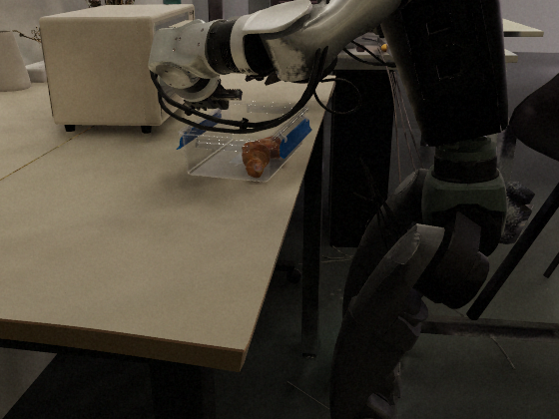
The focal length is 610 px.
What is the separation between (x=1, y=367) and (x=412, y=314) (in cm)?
110.1

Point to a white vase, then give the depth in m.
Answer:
(2, 71), 1.323 m

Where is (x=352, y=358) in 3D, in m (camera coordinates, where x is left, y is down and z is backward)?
(-0.107, 0.217, -0.889)

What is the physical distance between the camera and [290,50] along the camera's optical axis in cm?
61.4

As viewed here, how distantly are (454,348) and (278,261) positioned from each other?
64.5 cm

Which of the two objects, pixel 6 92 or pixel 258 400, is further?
pixel 258 400

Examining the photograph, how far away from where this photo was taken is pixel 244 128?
0.676m

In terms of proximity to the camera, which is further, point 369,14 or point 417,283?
point 417,283

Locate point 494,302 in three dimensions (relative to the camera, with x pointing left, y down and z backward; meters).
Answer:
(-0.709, 0.308, -2.026)

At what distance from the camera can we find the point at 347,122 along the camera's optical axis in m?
2.225

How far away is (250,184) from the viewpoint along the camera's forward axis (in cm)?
77.5

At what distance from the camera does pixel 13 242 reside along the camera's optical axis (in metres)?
0.611

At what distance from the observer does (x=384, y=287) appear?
83.3 cm

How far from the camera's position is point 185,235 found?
62.7 centimetres

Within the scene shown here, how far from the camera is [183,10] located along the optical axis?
3.683 feet

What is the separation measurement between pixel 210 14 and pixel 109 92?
71.95 inches

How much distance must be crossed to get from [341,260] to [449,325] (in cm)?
70.4

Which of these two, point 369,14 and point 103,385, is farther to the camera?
point 103,385
